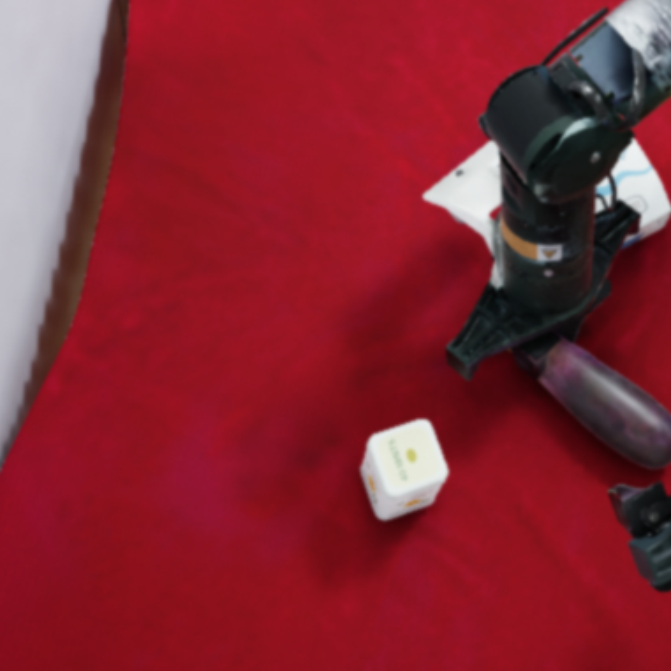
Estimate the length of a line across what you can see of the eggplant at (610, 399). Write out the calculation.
Real size ≈ 4.2 cm
Endpoints: (590, 429), (625, 378)
Size in the image = √((625 − 590)² + (429 − 378)²) = 62 px
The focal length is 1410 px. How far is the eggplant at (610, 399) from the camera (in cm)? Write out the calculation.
Depth = focal length × real size ÷ size in the image = 1410 × 4.2 ÷ 62 = 95.5 cm
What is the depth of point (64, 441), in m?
0.930
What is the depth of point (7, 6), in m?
0.794
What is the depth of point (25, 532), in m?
0.906
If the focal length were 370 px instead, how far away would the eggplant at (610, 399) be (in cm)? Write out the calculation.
Depth = focal length × real size ÷ size in the image = 370 × 4.2 ÷ 62 = 25.1 cm
